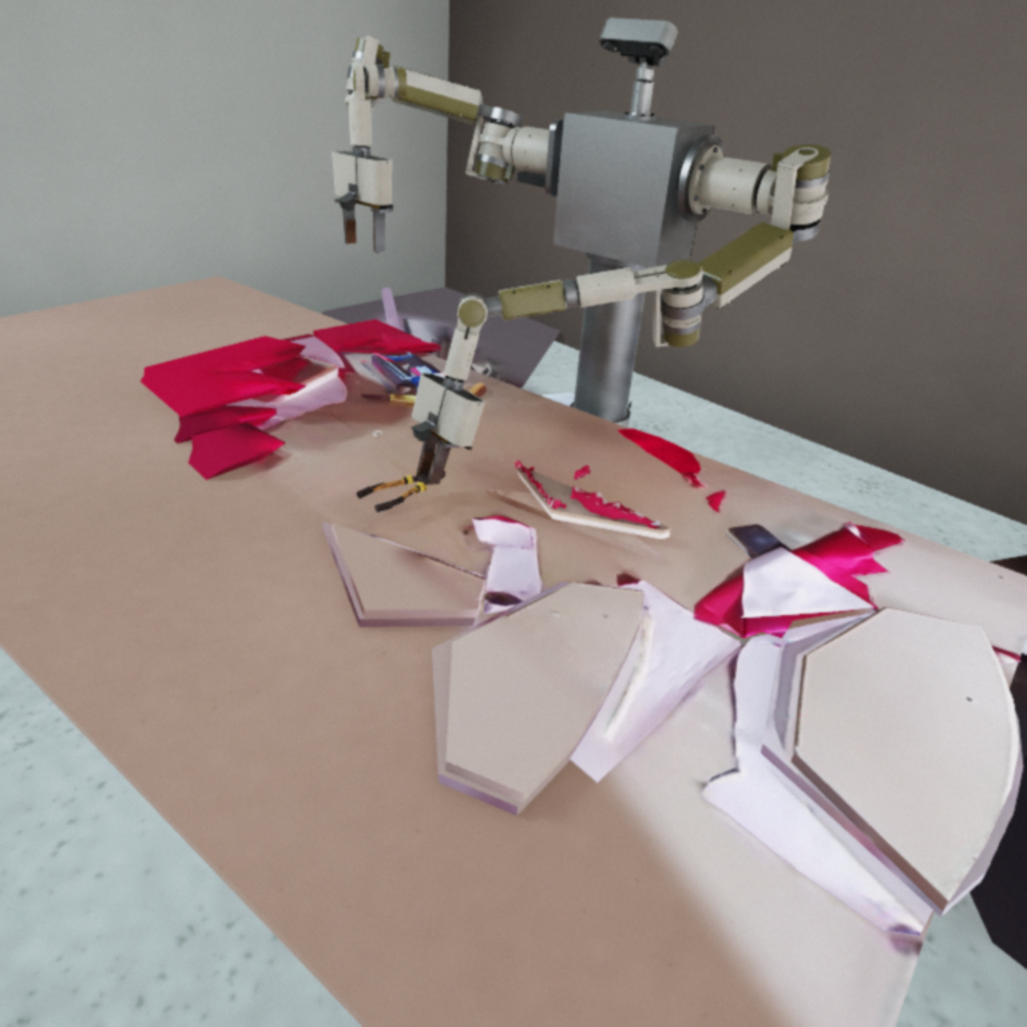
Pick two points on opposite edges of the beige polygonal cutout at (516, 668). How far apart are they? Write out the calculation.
Real span ~ 22.0 cm
Edges: (452, 642), (601, 704)
Apparent span = sqrt((601 - 452)**2 + (704 - 642)**2) = 161 px
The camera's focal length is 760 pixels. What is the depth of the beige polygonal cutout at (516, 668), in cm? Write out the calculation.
Depth = focal length * real span / apparent span = 760 * 22.0 / 161 = 103.9 cm
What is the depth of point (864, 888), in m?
0.81
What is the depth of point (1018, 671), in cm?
148.6
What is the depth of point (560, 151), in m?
1.69
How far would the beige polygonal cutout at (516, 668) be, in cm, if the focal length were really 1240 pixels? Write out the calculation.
Depth = focal length * real span / apparent span = 1240 * 22.0 / 161 = 169.4 cm
